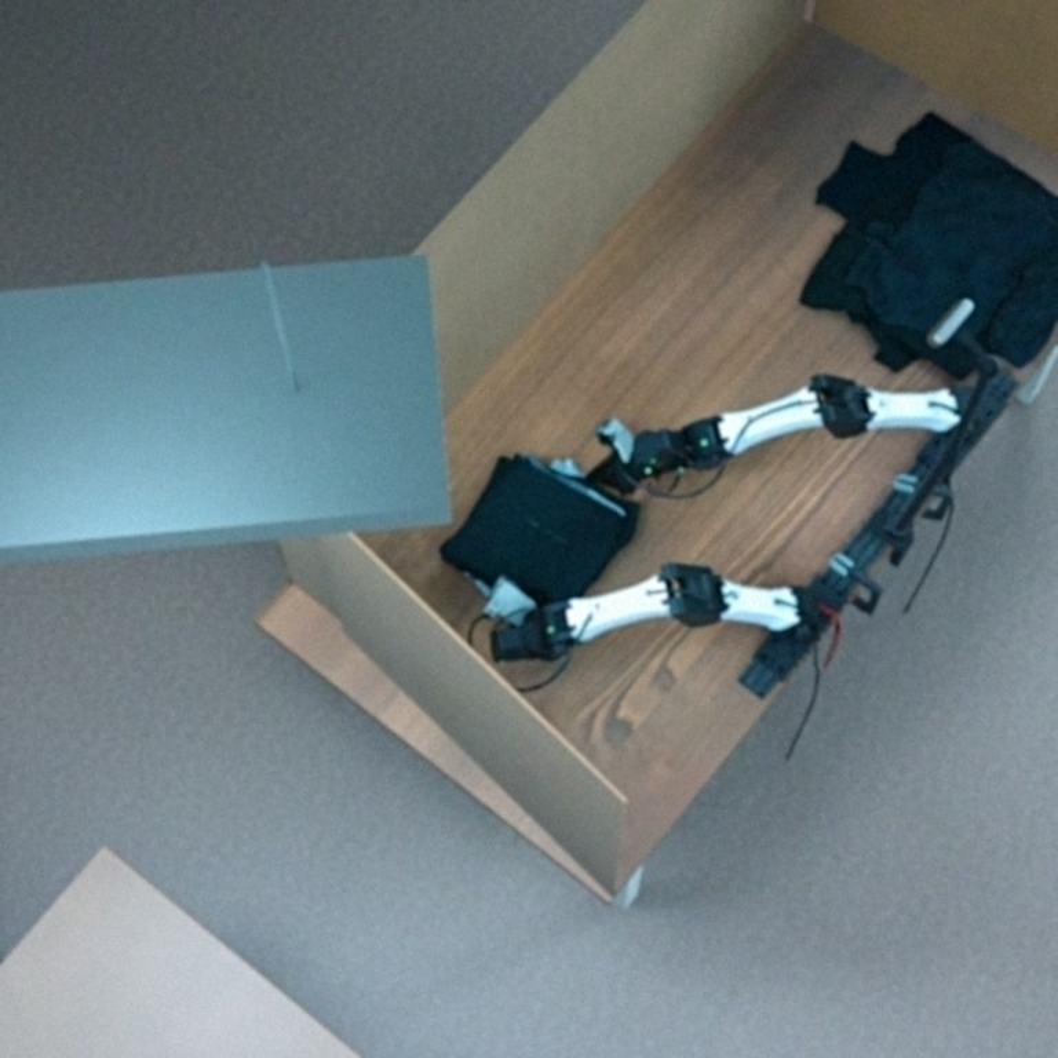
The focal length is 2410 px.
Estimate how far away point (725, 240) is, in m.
4.70
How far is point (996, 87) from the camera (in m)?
4.69
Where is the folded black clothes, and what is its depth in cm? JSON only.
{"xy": [525, 521], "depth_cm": 444.1}
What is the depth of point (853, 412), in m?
4.26
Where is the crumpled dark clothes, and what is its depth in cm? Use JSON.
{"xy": [864, 203], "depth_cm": 472.0}
